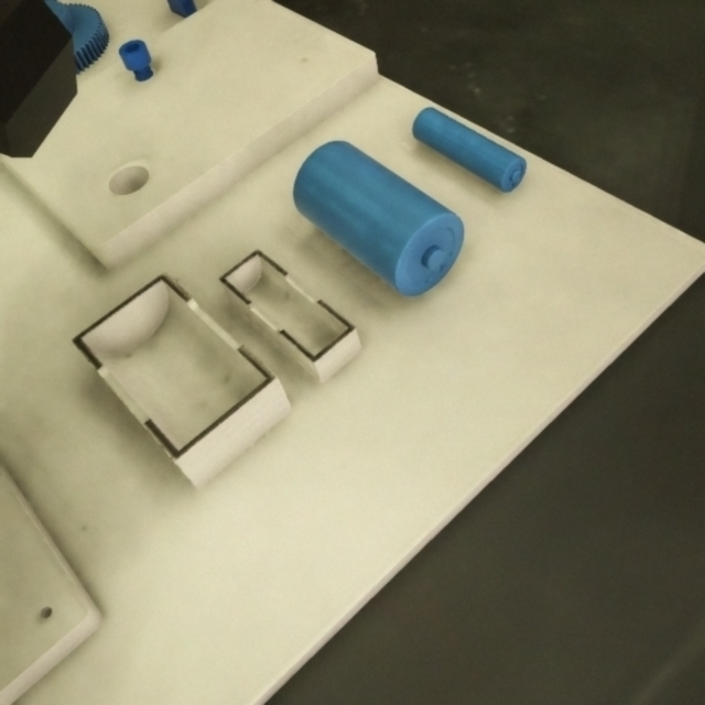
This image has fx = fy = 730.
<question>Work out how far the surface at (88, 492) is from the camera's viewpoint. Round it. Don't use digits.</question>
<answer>twenty-four centimetres</answer>
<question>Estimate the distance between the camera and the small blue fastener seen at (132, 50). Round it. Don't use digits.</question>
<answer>thirty-four centimetres</answer>
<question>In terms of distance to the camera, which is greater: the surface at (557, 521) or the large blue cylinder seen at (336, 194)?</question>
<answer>the large blue cylinder seen at (336, 194)</answer>
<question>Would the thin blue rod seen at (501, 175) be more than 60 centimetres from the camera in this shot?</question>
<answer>no</answer>
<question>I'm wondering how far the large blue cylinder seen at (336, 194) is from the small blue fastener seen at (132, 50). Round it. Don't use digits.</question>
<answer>fifteen centimetres</answer>
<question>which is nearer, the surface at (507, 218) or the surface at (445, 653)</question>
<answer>the surface at (445, 653)</answer>
